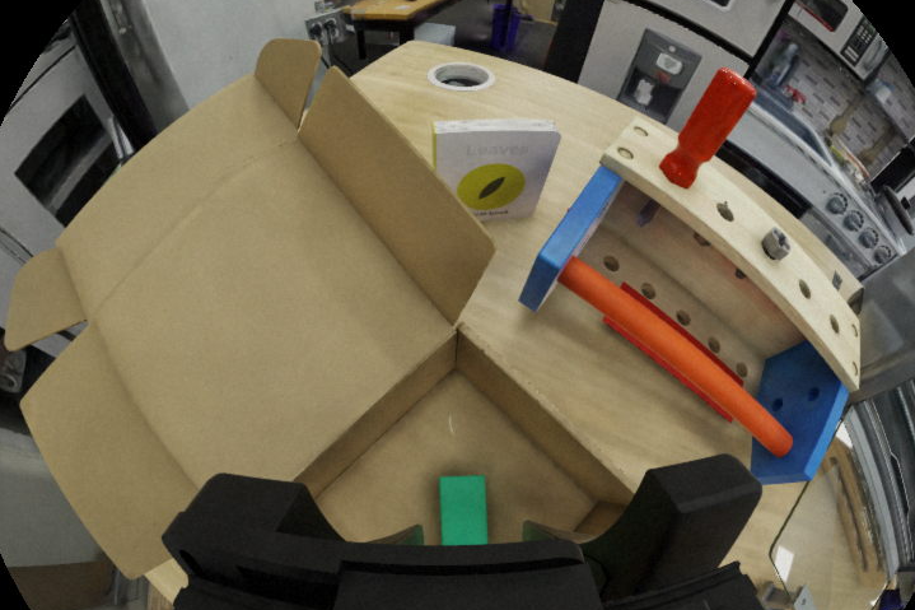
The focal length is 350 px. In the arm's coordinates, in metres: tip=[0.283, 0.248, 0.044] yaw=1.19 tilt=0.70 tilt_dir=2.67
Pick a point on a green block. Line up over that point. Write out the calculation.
Green block: pixel (471, 512)
Spot straight below the gripper: (464, 514)
Error right in the image ≈ 0.004 m
Error up in the image ≈ 0.001 m
Image right, in the arm's axes = (cos(yaw), sin(yaw)) = (cos(1.19), sin(1.19)) = (0.372, 0.928)
Image up, in the arm's axes = (-sin(yaw), cos(yaw)) = (-0.928, 0.372)
Move = error right · image right + error up · image up = 0.004 · (0.372, 0.928) + 0.001 · (-0.928, 0.372) = (0.001, 0.004) m
New position = tip + move = (0.283, 0.248) + (0.001, 0.004) = (0.284, 0.252) m
Distance to move = √(0.001² + 0.004²) = 0.004 m
Lined up already (within 0.02 m)? 0.004 < 0.02, so yes
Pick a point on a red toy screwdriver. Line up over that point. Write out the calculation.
Red toy screwdriver: pixel (700, 144)
Spot straight below the gripper: (464, 514)
Error right in the image ≈ 0.124 m
Error up in the image ≈ 0.172 m
Image right, in the arm's axes = (cos(yaw), sin(yaw)) = (cos(1.19), sin(1.19)) = (0.372, 0.928)
Image up, in the arm's axes = (-sin(yaw), cos(yaw)) = (-0.928, 0.372)
Move = error right · image right + error up · image up = 0.124 · (0.372, 0.928) + 0.172 · (-0.928, 0.372) = (-0.113, 0.179) m
New position = tip + move = (0.283, 0.248) + (-0.113, 0.179) = (0.170, 0.427) m
Distance to move = √((-0.113)² + 0.179²) = 0.212 m
Lined up already (within 0.02 m)? 0.212 ≥ 0.02, so no
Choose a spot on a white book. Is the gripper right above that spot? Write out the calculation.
White book: pixel (498, 166)
Spot straight below the gripper: (464, 514)
Error right in the image ≈ 0.028 m
Error up in the image ≈ 0.228 m
Image right, in the arm's axes = (cos(yaw), sin(yaw)) = (cos(1.19), sin(1.19)) = (0.372, 0.928)
Image up, in the arm's axes = (-sin(yaw), cos(yaw)) = (-0.928, 0.372)
Move = error right · image right + error up · image up = 0.028 · (0.372, 0.928) + 0.228 · (-0.928, 0.372) = (-0.201, 0.111) m
New position = tip + move = (0.283, 0.248) + (-0.201, 0.111) = (0.082, 0.359) m
Distance to move = √((-0.201)² + 0.111²) = 0.230 m
Lined up (within 0.02 m)? 0.230 ≥ 0.02, so no
